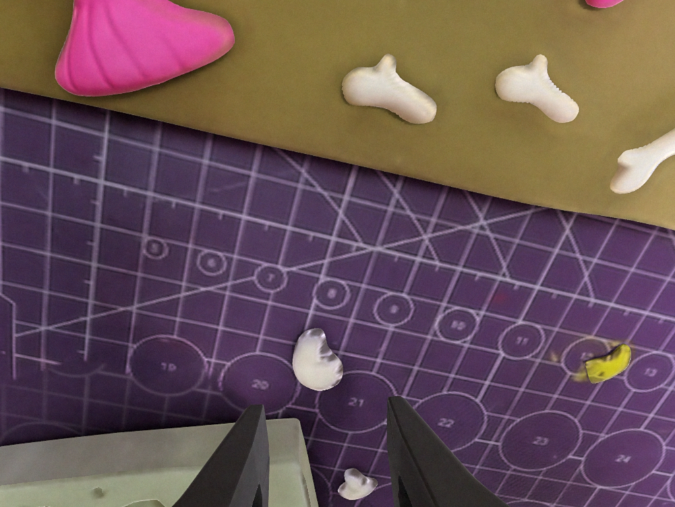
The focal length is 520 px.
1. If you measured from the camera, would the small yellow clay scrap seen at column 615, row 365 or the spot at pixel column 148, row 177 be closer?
The spot at pixel column 148, row 177
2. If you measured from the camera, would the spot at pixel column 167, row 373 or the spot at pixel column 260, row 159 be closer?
The spot at pixel column 260, row 159
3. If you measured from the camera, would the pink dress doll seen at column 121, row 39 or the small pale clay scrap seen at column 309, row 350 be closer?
The pink dress doll
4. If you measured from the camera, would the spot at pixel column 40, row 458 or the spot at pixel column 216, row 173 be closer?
The spot at pixel column 216, row 173
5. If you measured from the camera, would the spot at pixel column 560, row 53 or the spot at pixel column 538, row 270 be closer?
The spot at pixel column 560, row 53
